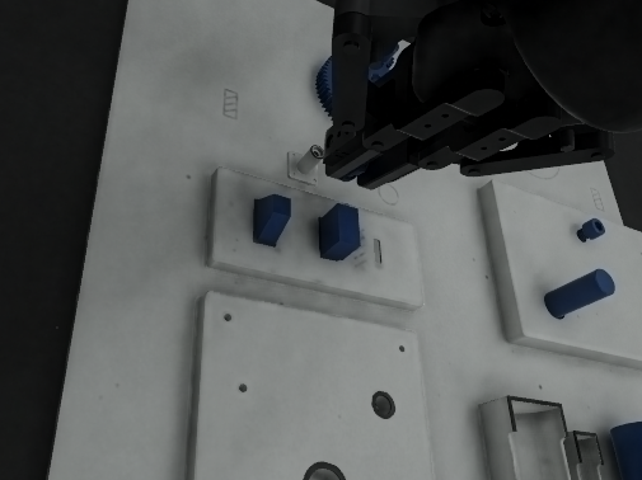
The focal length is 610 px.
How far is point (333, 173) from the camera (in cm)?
27.5
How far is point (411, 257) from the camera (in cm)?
32.4
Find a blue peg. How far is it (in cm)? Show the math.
Location: (595, 282)
Edge pixels: (545, 307), (612, 278)
Apparent size = sqrt((612 - 545)**2 + (307 - 278)**2) = 73 px
True size ~ 3.9 cm
Distance = focal length * true size / apparent size = 610 * 3.9 / 73 = 32.6 cm
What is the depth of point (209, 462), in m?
0.23
